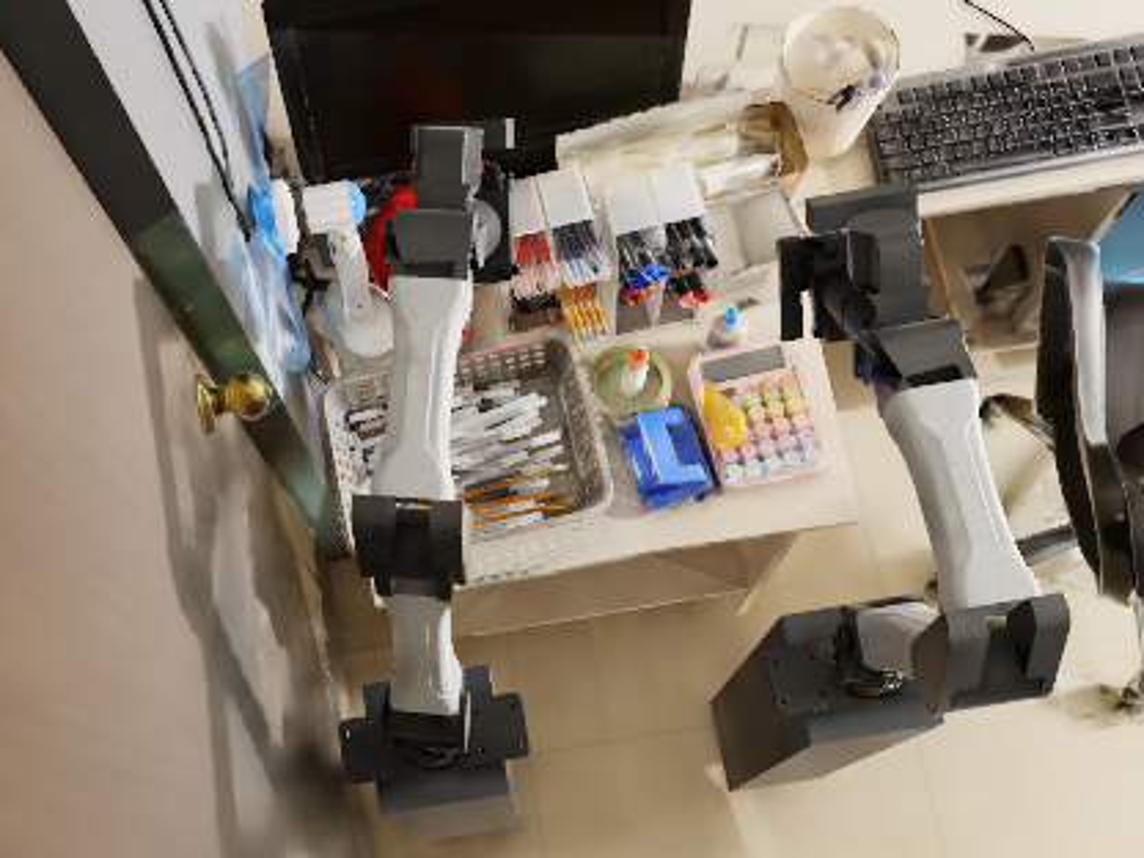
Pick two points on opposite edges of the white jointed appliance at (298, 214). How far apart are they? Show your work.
Real size: about 12.1 cm
Edge pixels: (248, 226), (362, 199)
Apparent size = sqrt((362 - 248)^2 + (226 - 199)^2) = 117 px
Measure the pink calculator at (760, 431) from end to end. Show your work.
Real size: about 16.1 cm
Edge pixels: (734, 346), (776, 483)
Apparent size = sqrt((776 - 734)^2 + (483 - 346)^2) = 143 px
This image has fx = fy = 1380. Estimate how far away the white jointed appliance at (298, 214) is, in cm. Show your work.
Distance = focal length * real size / apparent size = 1380 * 12.1 / 117 = 142.7 cm
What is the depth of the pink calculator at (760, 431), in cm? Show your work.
Distance = focal length * real size / apparent size = 1380 * 16.1 / 143 = 155.4 cm
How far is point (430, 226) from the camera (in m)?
1.120
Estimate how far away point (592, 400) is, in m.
1.499
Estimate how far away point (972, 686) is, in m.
1.061
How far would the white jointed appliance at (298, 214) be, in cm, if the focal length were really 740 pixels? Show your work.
Distance = focal length * real size / apparent size = 740 * 12.1 / 117 = 76.5 cm
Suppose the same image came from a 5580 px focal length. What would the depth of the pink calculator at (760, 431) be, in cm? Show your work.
Distance = focal length * real size / apparent size = 5580 * 16.1 / 143 = 628.2 cm
